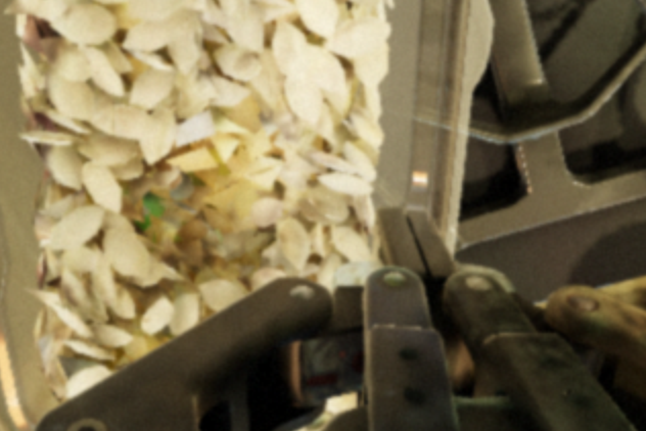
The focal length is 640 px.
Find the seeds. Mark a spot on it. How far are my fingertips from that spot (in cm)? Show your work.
Where the fingertips would meet: at (397, 243), depth ~ 17.2 cm
Seeds: at (221, 92), depth ~ 18.8 cm
Ahead = object depth - fingertip depth = 18.8 - 17.2 = 1.6 cm
Right of the fingertips ~ -4.8 cm
Down from the fingertips ~ -4.4 cm
Distance = sqrt(ahead**2 + right**2 + down**2) = sqrt(1.6**2 + (-4.8)**2 + (-4.4)**2) = 6.7 cm
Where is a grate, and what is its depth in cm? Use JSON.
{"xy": [510, 43], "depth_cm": 30.7}
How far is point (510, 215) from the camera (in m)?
0.341
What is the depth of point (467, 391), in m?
0.129
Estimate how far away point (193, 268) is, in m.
0.220
